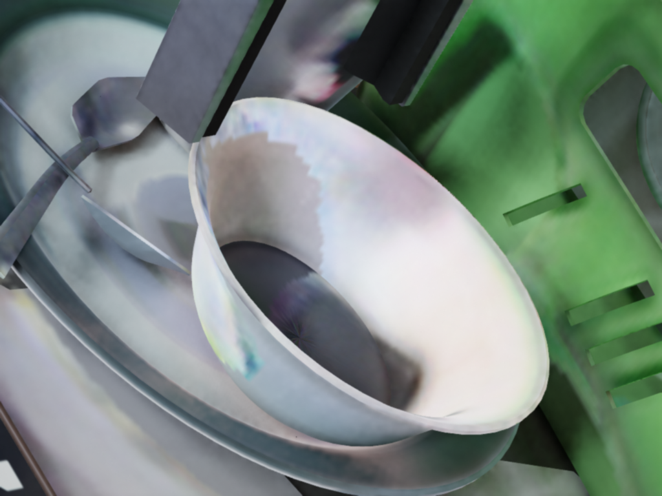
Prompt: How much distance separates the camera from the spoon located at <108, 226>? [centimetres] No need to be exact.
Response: 73

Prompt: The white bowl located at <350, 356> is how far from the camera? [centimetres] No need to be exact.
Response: 78

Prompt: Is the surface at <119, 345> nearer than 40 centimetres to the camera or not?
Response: no

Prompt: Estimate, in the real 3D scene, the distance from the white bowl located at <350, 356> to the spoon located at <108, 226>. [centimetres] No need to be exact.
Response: 10

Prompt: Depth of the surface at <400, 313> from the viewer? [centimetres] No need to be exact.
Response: 80

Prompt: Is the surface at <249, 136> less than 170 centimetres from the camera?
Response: yes

